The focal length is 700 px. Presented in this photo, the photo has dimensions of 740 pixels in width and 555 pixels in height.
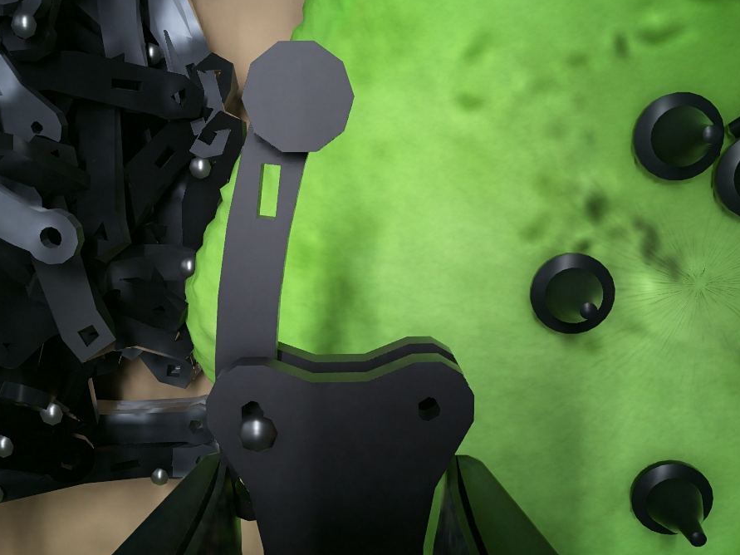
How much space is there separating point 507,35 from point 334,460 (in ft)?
0.289

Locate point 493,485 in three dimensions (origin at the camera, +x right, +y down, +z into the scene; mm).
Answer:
(13, 23, 76)

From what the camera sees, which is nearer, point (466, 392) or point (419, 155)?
point (466, 392)

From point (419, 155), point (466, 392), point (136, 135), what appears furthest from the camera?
point (136, 135)

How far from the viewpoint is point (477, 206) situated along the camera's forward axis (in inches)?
5.33

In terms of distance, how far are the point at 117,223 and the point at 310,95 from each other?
0.077 metres

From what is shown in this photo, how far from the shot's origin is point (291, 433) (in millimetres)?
75

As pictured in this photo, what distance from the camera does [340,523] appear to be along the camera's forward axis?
3.05 inches

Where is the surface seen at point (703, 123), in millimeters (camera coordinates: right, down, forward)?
(56, -26, 120)

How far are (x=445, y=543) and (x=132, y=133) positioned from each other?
0.119 metres

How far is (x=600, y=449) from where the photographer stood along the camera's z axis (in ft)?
0.472

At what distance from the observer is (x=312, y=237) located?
0.138 metres

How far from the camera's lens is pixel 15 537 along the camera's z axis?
19.0 centimetres

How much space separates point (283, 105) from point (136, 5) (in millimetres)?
90

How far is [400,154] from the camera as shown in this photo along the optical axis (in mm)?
134

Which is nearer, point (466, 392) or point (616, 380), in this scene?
point (466, 392)

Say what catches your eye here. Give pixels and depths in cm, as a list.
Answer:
- black funnel-shaped cone (578, 284): 12.8 cm
- dark grey linkage (378, 455): 7.6 cm

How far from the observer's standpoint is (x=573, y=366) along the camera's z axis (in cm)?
14.1
